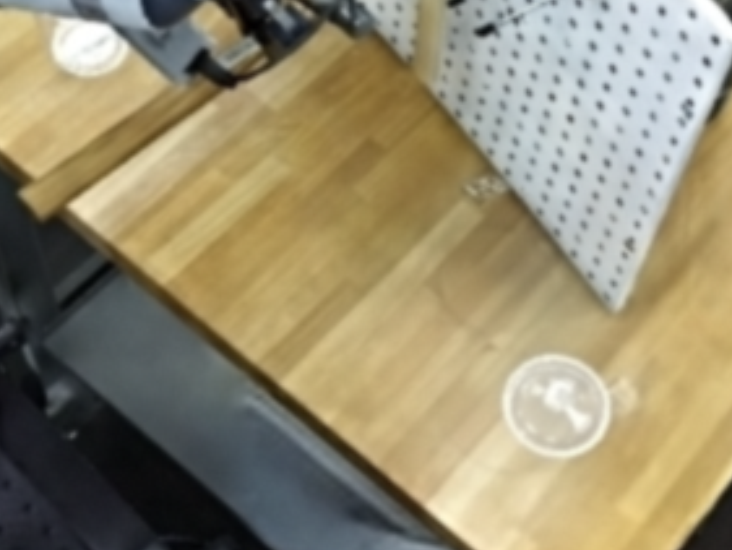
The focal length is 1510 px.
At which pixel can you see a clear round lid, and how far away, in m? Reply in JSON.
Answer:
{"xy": [543, 415], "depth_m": 1.261}

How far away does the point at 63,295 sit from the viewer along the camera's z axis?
196.6cm

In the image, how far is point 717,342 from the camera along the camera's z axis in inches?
51.94

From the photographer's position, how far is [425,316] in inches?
52.00

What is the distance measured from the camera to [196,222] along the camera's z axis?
1.355 meters

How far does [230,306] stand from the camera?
1319mm

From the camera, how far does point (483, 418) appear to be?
1280mm
